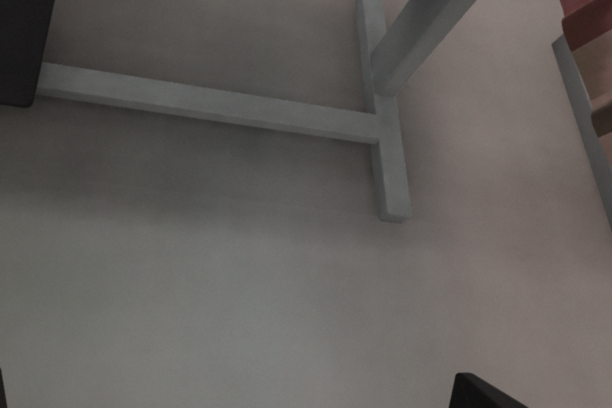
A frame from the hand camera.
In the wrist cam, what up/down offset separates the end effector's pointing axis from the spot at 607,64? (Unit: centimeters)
Up 1.9 centimeters

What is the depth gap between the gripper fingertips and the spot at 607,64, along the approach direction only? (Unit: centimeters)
Approximately 25.7 centimeters

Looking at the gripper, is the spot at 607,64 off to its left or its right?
Right

